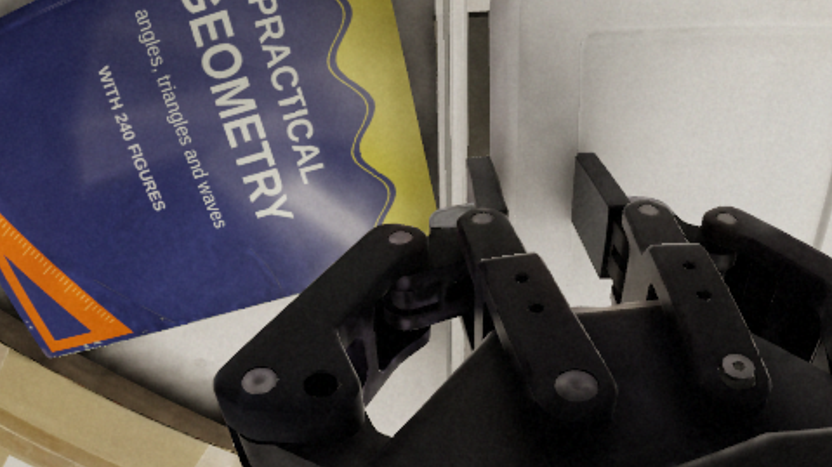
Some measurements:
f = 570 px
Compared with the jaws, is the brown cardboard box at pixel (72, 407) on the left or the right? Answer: left
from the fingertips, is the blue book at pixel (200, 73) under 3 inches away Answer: no
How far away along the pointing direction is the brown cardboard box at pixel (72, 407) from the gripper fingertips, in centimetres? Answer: 4 centimetres
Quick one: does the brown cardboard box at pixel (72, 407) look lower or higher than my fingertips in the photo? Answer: lower
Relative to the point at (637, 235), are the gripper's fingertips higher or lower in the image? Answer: higher
